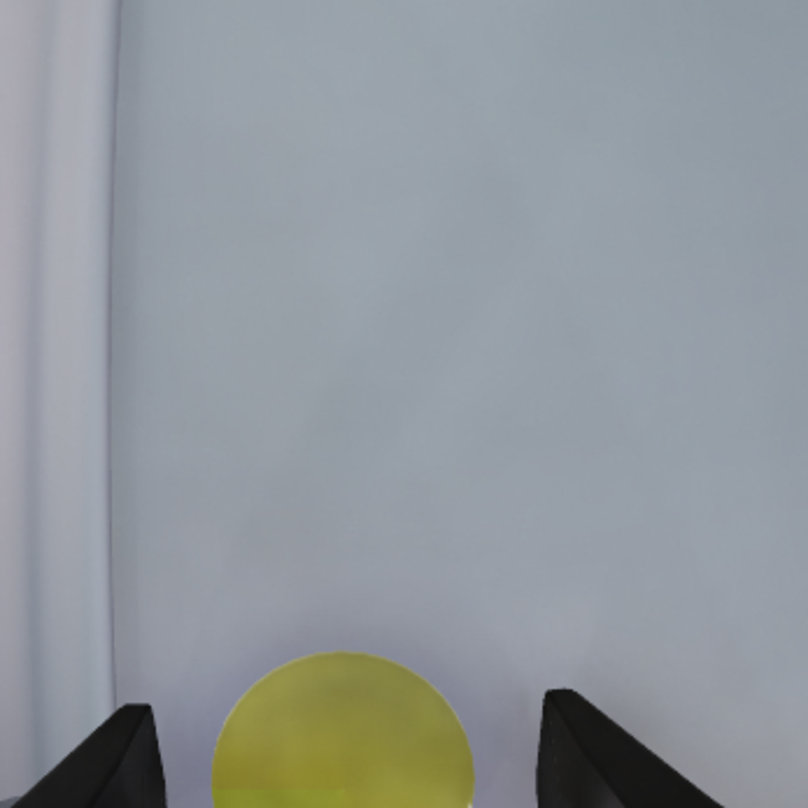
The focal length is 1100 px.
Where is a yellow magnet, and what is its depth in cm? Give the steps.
Position in the image: (387, 769)
Edges: (211, 778), (475, 778)
Apparent span = 475 - 211 = 264 px
True span ≈ 2.7 cm
Depth = focal length · true span / apparent span = 1100 · 2.7 / 264 = 11.2 cm
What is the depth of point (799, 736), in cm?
11.7
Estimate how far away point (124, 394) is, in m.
0.122
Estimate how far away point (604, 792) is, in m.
0.085
